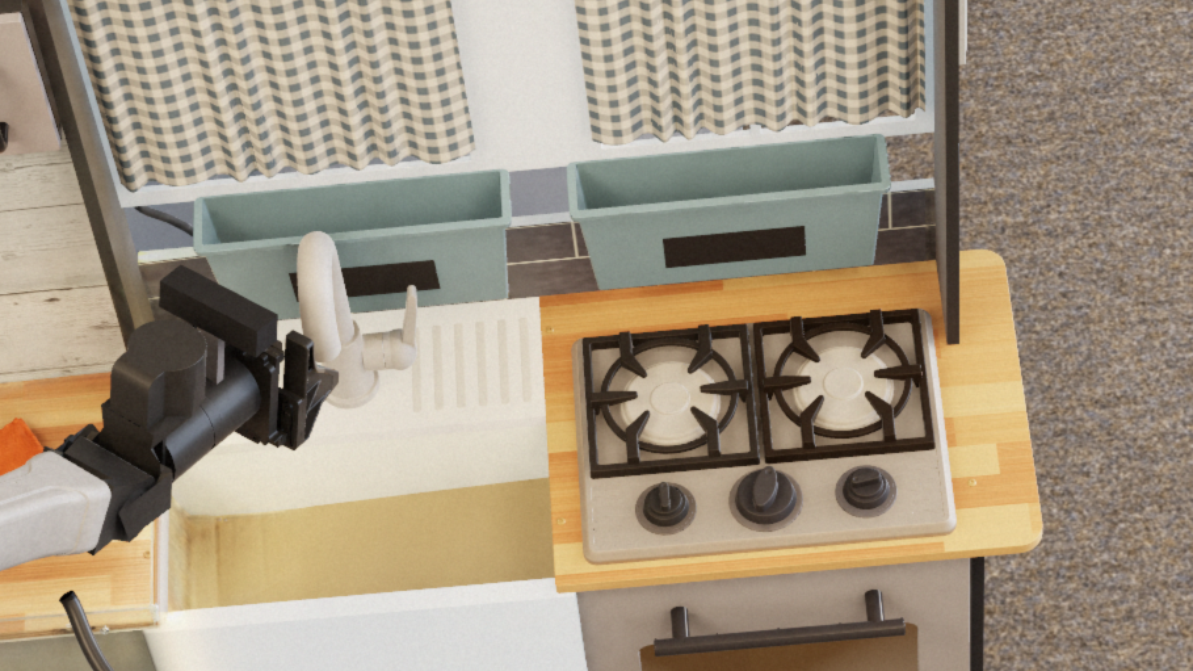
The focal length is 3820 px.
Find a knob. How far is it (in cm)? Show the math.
Position in the image: (760, 502)
Edge pixels: (738, 510), (791, 484)
Size in pixels = sqrt((791 - 738)**2 + (510 - 484)**2) = 59 px
Actual size ~ 4.7 cm
Distance from the camera = focal length * actual size / size in pixels = 3820 * 4.7 / 59 = 304.3 cm
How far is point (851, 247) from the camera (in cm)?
308.9
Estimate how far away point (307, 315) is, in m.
2.94
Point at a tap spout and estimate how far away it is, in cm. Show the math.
Position in the image: (324, 318)
Edge pixels: (307, 234), (334, 358)
Size in pixels = sqrt((334 - 307)**2 + (358 - 234)**2) = 127 px
Actual size ~ 9.9 cm
Distance from the camera = focal length * actual size / size in pixels = 3820 * 9.9 / 127 = 297.8 cm
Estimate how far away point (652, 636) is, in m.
3.11
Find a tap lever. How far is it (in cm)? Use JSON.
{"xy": [403, 348], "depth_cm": 310.6}
